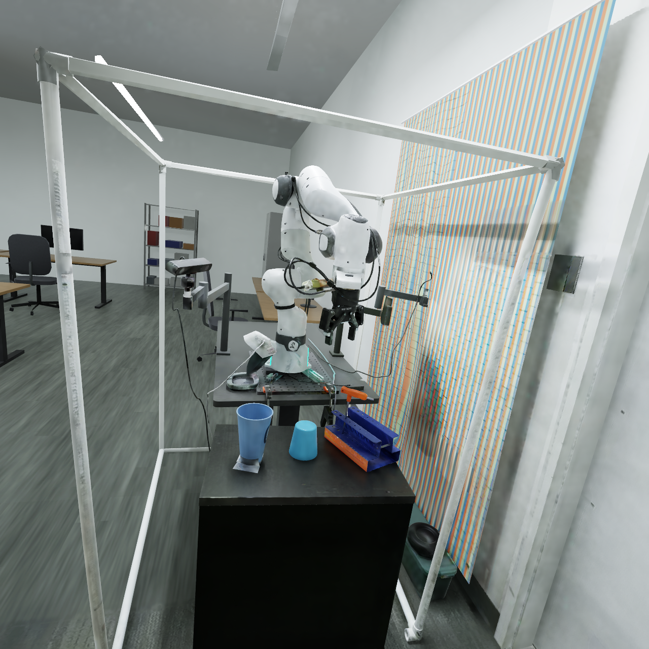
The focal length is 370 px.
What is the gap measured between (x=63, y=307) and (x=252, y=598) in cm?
84.2

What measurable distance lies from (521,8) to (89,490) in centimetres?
247.7

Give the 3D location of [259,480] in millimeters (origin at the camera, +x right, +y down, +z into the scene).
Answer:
(-153, 368, 877)

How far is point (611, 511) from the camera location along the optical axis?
1264 mm

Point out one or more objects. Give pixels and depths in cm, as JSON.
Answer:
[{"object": "blue cup", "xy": [254, 432], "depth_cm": 89.4}, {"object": "corded electronic gadget", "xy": [255, 358], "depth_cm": 137.1}]

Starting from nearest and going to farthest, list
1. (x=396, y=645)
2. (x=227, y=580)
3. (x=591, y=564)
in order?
1. (x=227, y=580)
2. (x=591, y=564)
3. (x=396, y=645)

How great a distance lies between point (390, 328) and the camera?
2.527m

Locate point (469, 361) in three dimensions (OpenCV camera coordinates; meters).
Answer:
(0.663, 0.171, 1.702)

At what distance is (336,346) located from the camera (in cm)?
181.9

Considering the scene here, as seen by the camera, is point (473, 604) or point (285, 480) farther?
point (473, 604)

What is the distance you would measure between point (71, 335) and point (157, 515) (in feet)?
4.856

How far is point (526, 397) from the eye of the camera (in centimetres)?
148.5

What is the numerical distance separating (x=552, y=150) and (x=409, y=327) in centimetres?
119.7

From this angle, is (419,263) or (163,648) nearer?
(163,648)

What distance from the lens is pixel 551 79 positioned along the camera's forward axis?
1343mm

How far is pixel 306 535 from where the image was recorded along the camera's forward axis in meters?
0.876

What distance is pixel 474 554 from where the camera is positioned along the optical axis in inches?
62.55

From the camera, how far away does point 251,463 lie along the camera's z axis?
3.035 feet
